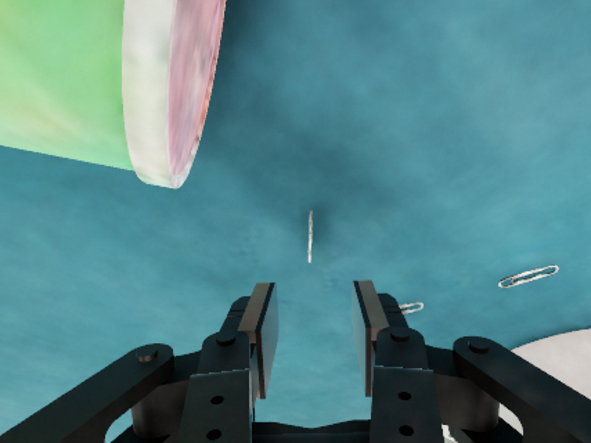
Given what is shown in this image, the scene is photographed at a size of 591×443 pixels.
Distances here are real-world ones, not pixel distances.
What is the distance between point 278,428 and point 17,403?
294mm

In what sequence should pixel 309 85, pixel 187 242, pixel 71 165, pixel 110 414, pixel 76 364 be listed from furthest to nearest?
pixel 76 364
pixel 187 242
pixel 71 165
pixel 309 85
pixel 110 414

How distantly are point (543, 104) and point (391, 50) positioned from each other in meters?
0.058

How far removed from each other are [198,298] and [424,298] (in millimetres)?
115

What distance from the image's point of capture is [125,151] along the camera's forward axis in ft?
0.263

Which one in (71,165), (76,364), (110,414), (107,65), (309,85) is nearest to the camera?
(107,65)

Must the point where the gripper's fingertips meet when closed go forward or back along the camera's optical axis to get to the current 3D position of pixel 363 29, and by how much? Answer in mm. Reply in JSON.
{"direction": "back", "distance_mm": 22}

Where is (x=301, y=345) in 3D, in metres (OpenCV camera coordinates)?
(0.003, 0.072, 0.247)

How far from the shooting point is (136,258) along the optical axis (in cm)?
19.8

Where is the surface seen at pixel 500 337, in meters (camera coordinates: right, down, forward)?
(0.118, 0.066, 0.241)

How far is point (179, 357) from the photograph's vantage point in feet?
0.375

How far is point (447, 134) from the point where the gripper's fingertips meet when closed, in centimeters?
8.0

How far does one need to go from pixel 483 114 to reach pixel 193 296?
156mm

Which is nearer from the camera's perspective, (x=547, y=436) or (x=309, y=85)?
(x=547, y=436)

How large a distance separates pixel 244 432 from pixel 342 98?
0.351ft

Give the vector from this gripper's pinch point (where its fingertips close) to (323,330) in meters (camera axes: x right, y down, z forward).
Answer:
(0.009, 0.028, 0.087)

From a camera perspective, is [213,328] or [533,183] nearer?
[533,183]

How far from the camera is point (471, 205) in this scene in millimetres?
174

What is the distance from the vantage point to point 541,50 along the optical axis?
0.131 meters

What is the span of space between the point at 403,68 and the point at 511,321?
16.4 cm

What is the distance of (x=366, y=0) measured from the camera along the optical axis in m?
0.122

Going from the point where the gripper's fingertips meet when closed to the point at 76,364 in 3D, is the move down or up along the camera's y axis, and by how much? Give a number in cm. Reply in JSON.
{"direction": "down", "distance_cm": 5.3}

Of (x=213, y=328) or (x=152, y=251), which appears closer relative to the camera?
(x=152, y=251)

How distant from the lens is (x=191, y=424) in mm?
75

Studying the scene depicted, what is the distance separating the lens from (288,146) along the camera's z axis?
0.156 metres

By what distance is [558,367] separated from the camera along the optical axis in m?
0.230

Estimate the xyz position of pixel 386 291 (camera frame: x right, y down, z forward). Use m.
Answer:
(0.046, 0.035, 0.213)
